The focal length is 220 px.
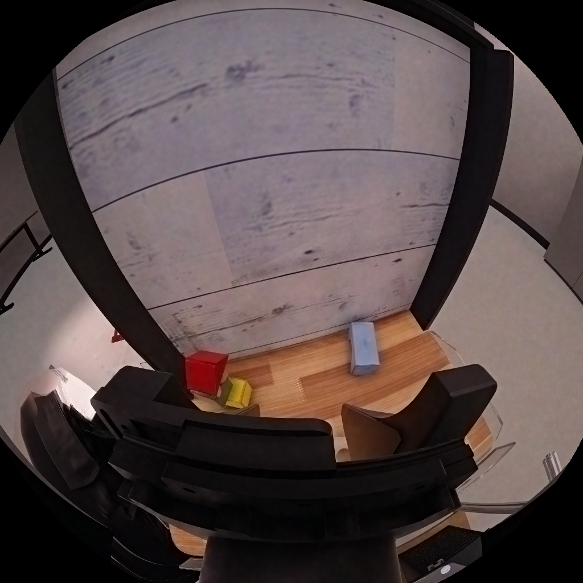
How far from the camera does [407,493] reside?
0.025 meters

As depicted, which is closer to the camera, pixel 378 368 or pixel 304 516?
pixel 304 516

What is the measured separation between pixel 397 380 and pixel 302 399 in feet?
0.387

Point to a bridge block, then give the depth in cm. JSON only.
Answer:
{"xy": [361, 357], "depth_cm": 23.8}

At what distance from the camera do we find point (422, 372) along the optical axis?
0.243 m

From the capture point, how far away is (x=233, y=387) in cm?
22.2

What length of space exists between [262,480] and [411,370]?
28.1 centimetres

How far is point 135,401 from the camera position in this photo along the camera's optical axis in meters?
0.038

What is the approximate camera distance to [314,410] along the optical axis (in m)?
0.227

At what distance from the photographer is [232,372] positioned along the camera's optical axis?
0.266 metres

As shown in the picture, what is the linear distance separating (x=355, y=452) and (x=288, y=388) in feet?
0.502

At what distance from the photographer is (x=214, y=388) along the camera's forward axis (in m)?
0.162

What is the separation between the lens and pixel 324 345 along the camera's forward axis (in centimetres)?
28.6

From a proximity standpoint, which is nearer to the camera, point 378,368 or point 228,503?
point 228,503

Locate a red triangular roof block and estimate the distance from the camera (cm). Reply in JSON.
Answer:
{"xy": [205, 364], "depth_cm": 16.2}

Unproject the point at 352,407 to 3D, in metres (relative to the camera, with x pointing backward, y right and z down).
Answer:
(-0.120, 0.037, 0.070)

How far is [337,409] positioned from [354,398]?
0.078 ft

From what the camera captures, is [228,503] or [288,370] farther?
[288,370]

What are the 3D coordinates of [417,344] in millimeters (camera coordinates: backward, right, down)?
(-272, 175, 73)
